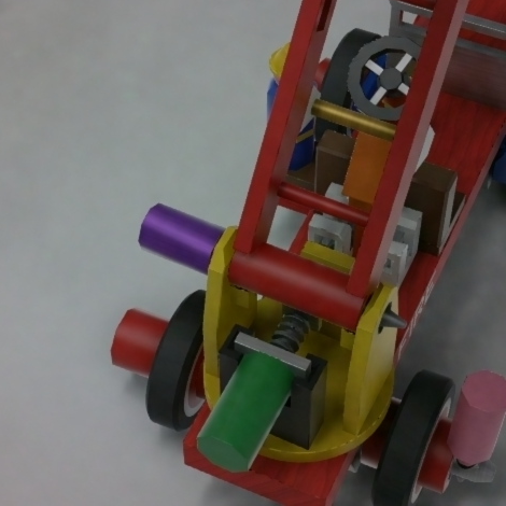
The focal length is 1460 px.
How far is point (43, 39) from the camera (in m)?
0.631
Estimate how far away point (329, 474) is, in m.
0.444
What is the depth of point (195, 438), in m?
0.454
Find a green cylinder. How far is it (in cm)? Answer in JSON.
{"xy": [271, 385], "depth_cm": 41.6}
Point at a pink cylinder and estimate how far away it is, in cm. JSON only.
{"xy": [481, 422], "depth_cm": 43.2}
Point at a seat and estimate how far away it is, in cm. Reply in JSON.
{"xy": [437, 200], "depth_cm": 47.0}
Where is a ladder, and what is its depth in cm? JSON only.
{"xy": [331, 296], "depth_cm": 41.5}
